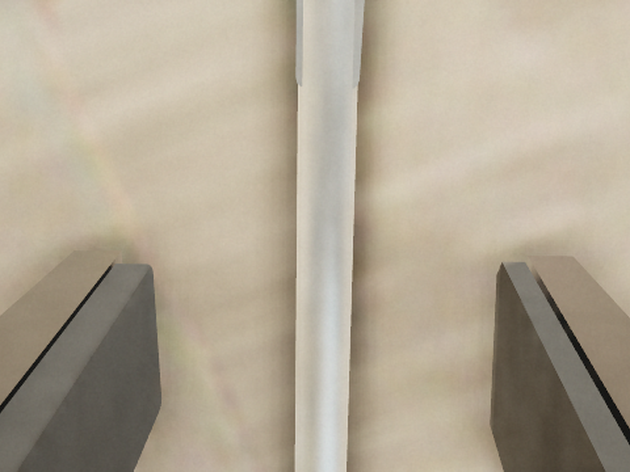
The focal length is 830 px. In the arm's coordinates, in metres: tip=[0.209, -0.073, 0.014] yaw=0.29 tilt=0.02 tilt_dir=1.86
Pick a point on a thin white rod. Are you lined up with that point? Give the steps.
Thin white rod: pixel (340, 37)
Where the gripper would land: (327, 316)
Error right in the image: about 0.001 m
Error up in the image: about 0.026 m
Image right, in the arm's axes = (cos(yaw), sin(yaw)) = (cos(0.29), sin(0.29)) = (0.958, 0.286)
Image up, in the arm's axes = (-sin(yaw), cos(yaw)) = (-0.286, 0.958)
Move = error right * image right + error up * image up = 0.001 * (0.958, 0.286) + 0.026 * (-0.286, 0.958) = (-0.006, 0.025) m
Goal = tip + move = (0.209, -0.073) + (-0.006, 0.025) = (0.203, -0.048) m
Length of the move = sqrt((-0.006)^2 + 0.025^2) = 0.026 m
Lined up (within 0.02 m)? 0.026 >= 0.02, so no
